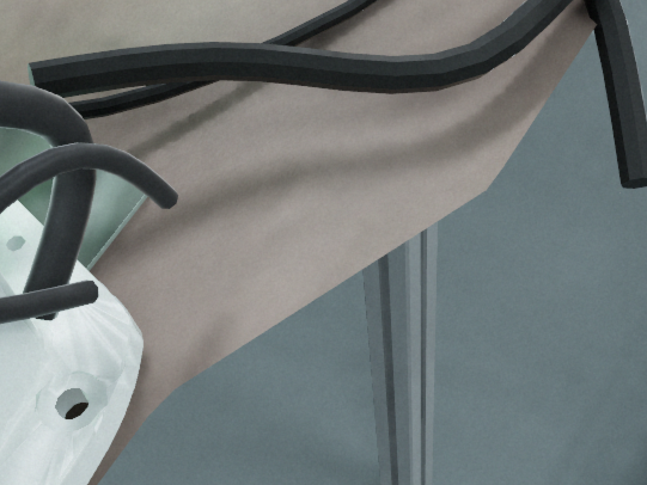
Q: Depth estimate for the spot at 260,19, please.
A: 0.32 m.
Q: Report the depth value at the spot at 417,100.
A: 0.29 m.
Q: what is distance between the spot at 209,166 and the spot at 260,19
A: 0.07 m.
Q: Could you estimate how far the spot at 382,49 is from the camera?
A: 0.30 m.
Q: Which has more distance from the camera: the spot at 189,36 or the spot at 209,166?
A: The spot at 189,36.
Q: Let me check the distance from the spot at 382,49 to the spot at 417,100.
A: 0.03 m.
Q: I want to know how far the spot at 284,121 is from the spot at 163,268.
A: 0.07 m.
